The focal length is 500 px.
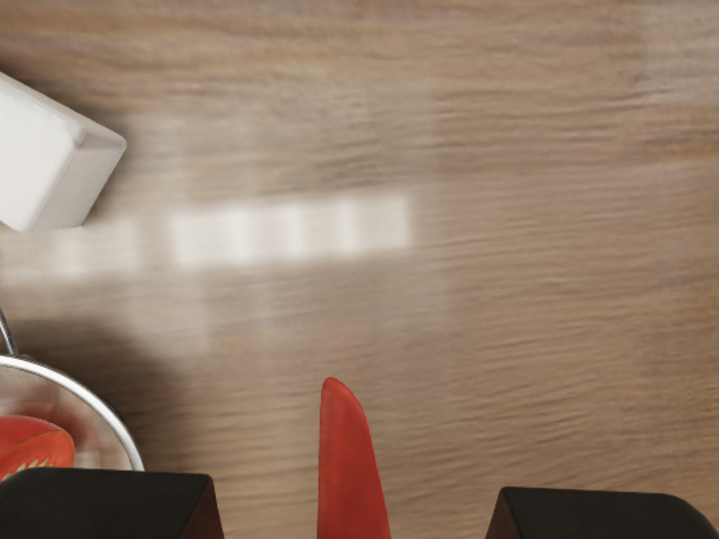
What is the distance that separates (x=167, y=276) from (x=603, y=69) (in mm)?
181

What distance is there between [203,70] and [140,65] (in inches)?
0.81

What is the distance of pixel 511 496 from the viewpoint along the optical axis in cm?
4.7

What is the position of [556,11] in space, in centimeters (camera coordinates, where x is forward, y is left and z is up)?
(18.3, -7.3, 9.6)

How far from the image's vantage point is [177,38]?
176 mm

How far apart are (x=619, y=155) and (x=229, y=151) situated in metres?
0.15

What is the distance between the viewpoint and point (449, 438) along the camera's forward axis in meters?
0.20

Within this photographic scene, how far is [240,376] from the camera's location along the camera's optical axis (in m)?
0.19

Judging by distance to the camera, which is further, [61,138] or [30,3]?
[30,3]

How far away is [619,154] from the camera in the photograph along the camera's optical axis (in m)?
0.19

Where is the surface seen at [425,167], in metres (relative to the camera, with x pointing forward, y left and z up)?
(0.187, -0.025, 0.038)

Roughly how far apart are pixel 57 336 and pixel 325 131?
0.401 feet

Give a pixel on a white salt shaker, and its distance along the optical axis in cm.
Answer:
(7, 144), 14.4 cm

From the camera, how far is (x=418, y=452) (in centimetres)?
20.2

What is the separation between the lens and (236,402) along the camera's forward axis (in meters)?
0.19

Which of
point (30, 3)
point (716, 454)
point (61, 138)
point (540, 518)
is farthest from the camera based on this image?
point (716, 454)

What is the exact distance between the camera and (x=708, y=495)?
8.44 inches

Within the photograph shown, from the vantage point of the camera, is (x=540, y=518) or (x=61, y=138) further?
(x=61, y=138)
